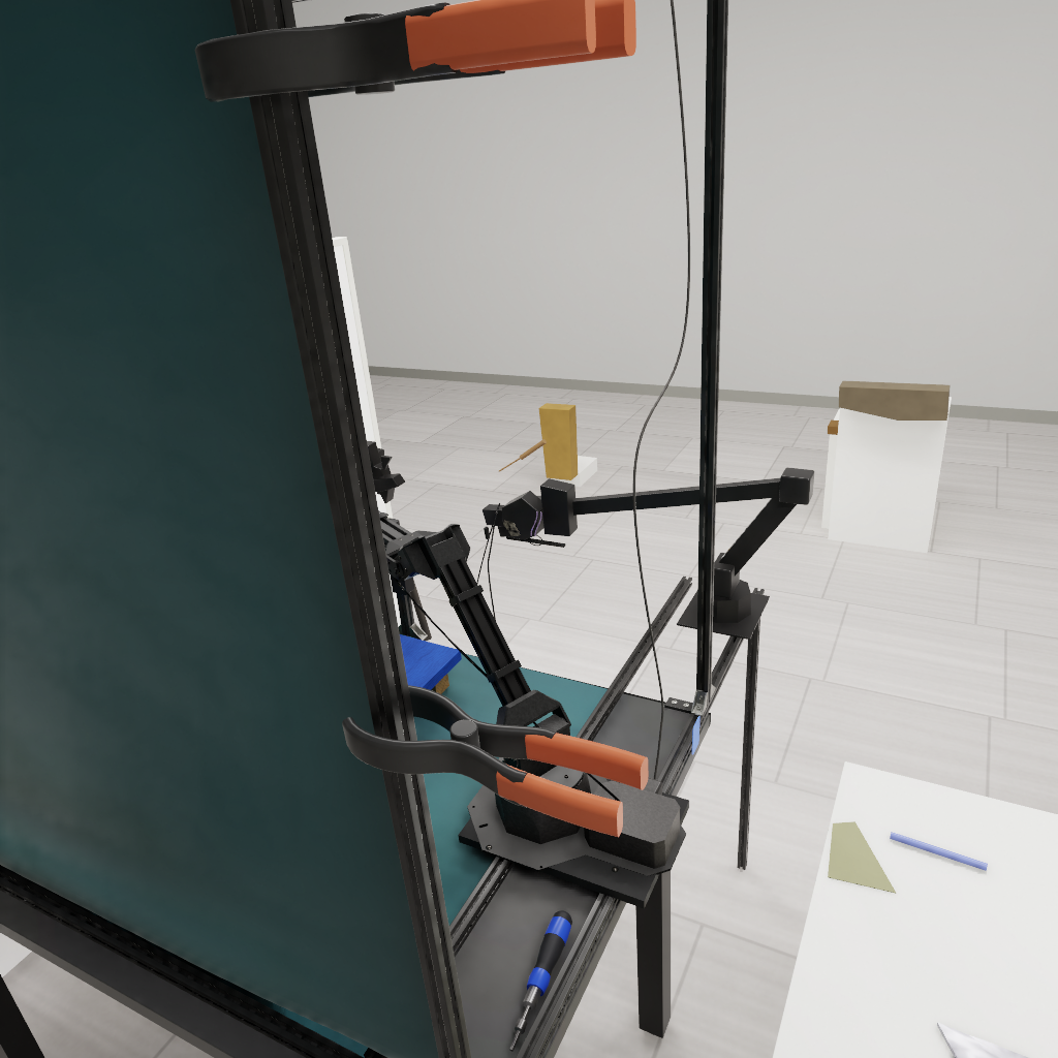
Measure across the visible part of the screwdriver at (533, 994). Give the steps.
Real size ≈ 16.7 cm
Edges: (513, 1051), (565, 911)
Size in the image = √((565 - 513)² + (1051 - 911)²) = 149 px
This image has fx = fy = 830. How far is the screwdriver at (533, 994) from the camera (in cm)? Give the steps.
Depth = focal length · real size / size in the image = 830 · 16.7 / 149 = 93.0 cm
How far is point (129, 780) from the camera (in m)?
0.811
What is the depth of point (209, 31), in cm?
41.2
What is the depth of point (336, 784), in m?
0.646
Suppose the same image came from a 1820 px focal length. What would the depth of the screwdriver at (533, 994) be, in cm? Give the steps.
Depth = focal length · real size / size in the image = 1820 · 16.7 / 149 = 204.0 cm
